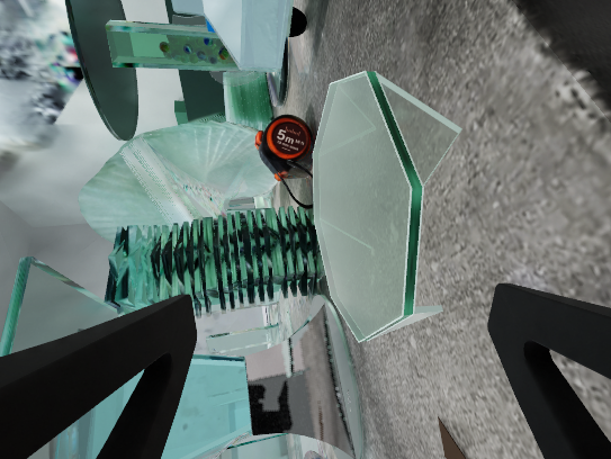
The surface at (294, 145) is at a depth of 38.3 cm.
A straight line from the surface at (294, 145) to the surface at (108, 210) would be 33.2 cm long.
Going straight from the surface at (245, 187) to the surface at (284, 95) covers 21.4 cm.
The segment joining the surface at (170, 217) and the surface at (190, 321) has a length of 49.4 cm.
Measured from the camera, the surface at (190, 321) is 8.6 cm away.
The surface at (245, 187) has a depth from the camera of 68.8 cm.
